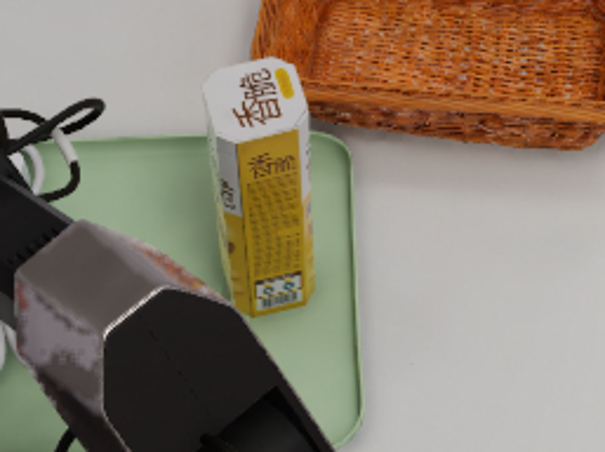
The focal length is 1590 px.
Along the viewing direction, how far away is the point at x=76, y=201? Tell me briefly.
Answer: I'd say 46.7 inches.
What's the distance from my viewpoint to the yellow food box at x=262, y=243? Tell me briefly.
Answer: Approximately 41.3 inches.
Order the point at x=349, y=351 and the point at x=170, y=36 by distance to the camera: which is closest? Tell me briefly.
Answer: I'd say the point at x=349, y=351.
